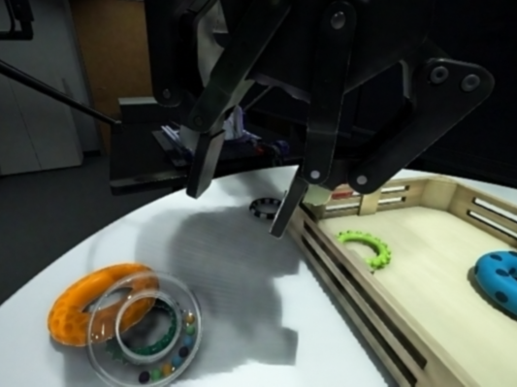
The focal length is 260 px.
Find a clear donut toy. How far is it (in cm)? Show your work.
Location: (106, 359)
Endpoints: (86, 328), (202, 328)
Span in the image = 202 − 86 = 116 px
Physical span ≈ 8.0 cm
Depth = focal length × physical span / span in the image = 260 × 8.0 / 116 = 17.9 cm
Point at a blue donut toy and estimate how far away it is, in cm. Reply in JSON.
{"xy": [506, 267], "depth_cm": 27.3}
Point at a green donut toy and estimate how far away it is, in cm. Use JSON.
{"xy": [385, 252], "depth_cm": 31.0}
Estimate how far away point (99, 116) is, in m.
0.941
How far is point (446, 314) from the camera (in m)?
0.246
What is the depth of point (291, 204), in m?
0.131
